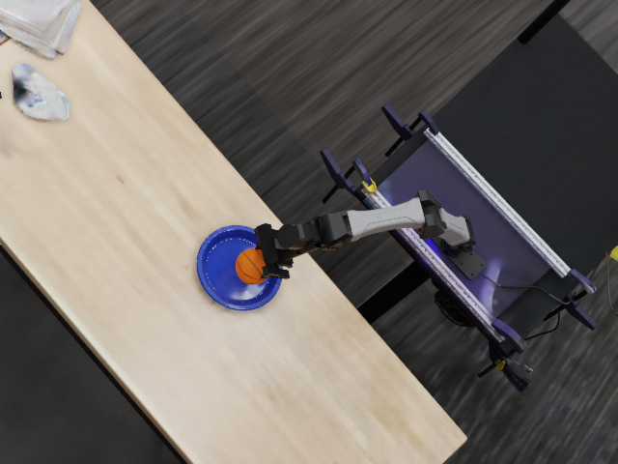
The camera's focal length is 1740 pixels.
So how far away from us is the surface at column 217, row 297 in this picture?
Around 14.1 feet.
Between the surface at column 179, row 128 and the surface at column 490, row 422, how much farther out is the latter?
My estimate is 3.6 feet.
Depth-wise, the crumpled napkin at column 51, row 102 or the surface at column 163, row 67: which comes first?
The crumpled napkin at column 51, row 102, I think.
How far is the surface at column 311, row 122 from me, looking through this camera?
It's 18.7 feet away.
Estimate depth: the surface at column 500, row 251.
15.1 feet, roughly.
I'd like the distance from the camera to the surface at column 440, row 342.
That's 18.3 feet.
